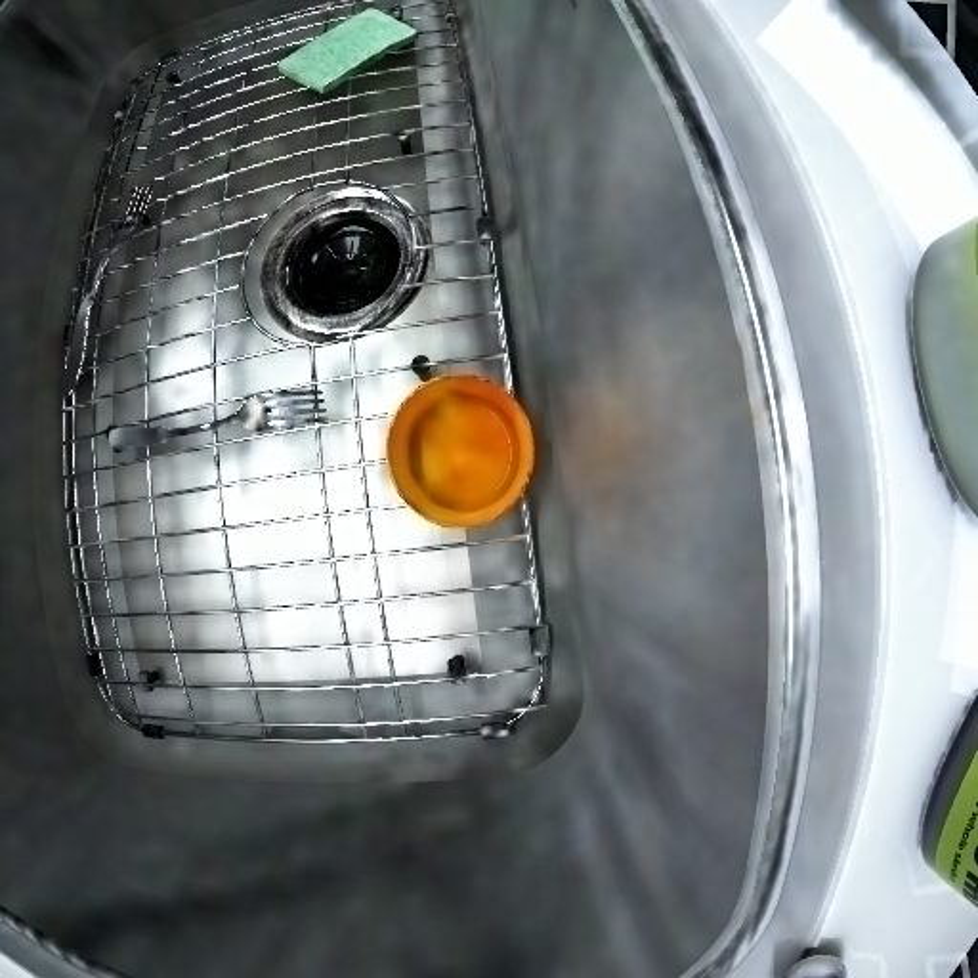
Query: Guess how far the green sponge is from the lens.
A) 0.438 m B) 0.269 m C) 0.102 m D) 0.165 m
Result: B) 0.269 m
Query: Guess how far the small orange bowl is from the lens.
A) 0.037 m B) 0.073 m C) 0.141 m D) 0.274 m
Result: D) 0.274 m
Query: Guess how far the fork @ (255, 417) is from the lens.
A) 0.275 m B) 0.057 m C) 0.126 m D) 0.026 m
Result: A) 0.275 m
Query: Guess how far the sink bottom grid is from the lens.
A) 0.043 m B) 0.273 m C) 0.148 m D) 0.080 m
Result: B) 0.273 m
Query: Width across the small orange bowl, please.
A) 0.132 m B) 0.391 m C) 0.227 m D) 0.076 m
Result: D) 0.076 m
